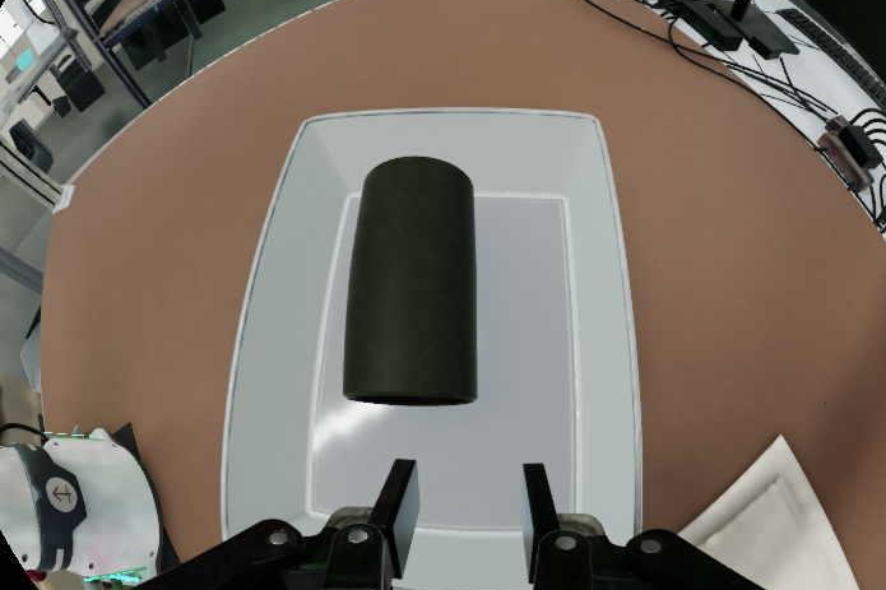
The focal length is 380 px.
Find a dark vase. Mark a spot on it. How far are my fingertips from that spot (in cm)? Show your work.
Where the fingertips would meet: pixel (471, 484), depth ≈ 11.6 cm
Dark vase: pixel (428, 320), depth ≈ 22.0 cm
Forward = object depth - fingertip depth = 22.0 - 11.6 = 10.4 cm
Right of the fingertips ≈ -2.9 cm
Down from the fingertips ≈ -4.3 cm
Straight-line distance = √(forward² + right² + down²) = √(10.4² + (-2.9)² + (-4.3)²) = 11.6 cm
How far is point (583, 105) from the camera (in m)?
0.416
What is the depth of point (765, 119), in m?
0.422
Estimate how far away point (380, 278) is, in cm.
22.7
